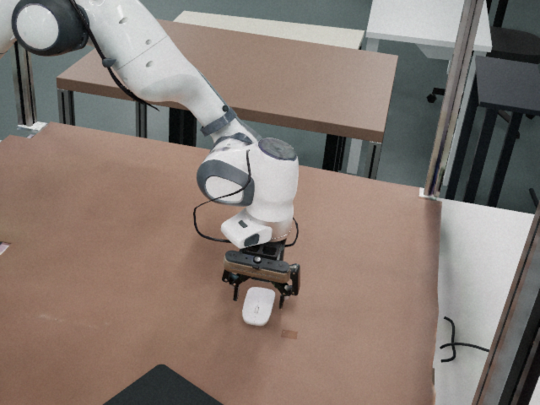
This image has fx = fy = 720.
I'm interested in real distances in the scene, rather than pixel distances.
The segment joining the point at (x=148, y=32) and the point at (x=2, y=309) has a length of 2ft.
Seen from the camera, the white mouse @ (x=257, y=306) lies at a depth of 5ft.
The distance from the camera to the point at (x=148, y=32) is 4ft.
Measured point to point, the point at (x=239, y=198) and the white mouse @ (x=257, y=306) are 1ft apart.
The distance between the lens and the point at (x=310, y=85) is 8ft.
